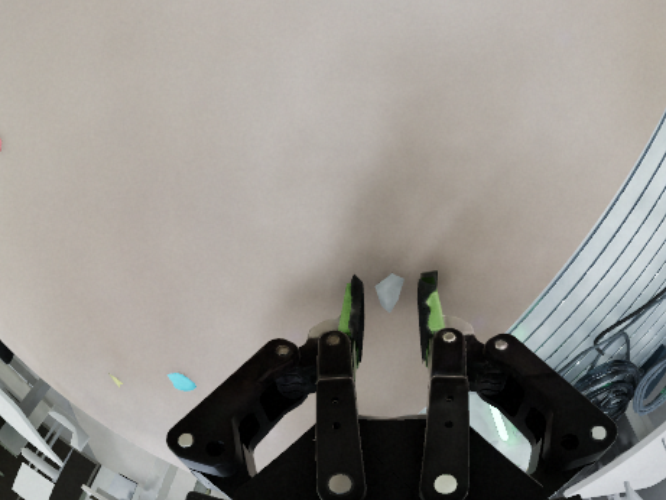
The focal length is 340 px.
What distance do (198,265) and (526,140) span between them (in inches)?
7.05

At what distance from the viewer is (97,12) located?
0.116 m

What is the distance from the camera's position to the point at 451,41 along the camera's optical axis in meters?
0.109

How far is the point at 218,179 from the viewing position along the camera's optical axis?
0.154m

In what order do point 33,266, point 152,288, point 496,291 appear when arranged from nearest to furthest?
1. point 496,291
2. point 152,288
3. point 33,266

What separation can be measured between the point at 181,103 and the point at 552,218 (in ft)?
0.614

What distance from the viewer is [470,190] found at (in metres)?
0.139

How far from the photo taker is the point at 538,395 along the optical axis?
0.279 ft

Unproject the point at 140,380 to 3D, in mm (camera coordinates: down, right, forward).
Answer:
(124, -179, 264)

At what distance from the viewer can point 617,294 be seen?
31.4 cm

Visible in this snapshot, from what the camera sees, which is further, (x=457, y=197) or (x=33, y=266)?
(x=33, y=266)

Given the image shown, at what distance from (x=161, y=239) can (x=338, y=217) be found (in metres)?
0.105

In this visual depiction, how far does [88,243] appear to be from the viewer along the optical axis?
0.626 ft

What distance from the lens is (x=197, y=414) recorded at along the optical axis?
3.68 inches

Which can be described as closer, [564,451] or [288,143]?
[564,451]

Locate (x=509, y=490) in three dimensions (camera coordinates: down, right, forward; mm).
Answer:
(64, 42, 63)

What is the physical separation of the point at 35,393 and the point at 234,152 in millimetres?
1492
